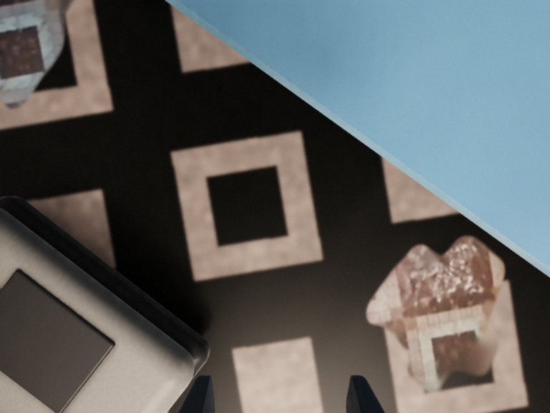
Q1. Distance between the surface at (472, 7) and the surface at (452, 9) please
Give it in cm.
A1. about 0.9 cm

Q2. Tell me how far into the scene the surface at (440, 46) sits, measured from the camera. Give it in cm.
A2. about 21.2 cm

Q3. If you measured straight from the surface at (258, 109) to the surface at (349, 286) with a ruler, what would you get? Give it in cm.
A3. about 40.7 cm

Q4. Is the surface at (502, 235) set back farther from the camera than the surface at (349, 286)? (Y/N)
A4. N

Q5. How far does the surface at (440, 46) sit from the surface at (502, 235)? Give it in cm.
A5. about 9.7 cm

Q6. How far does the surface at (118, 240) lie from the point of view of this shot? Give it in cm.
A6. about 89.8 cm

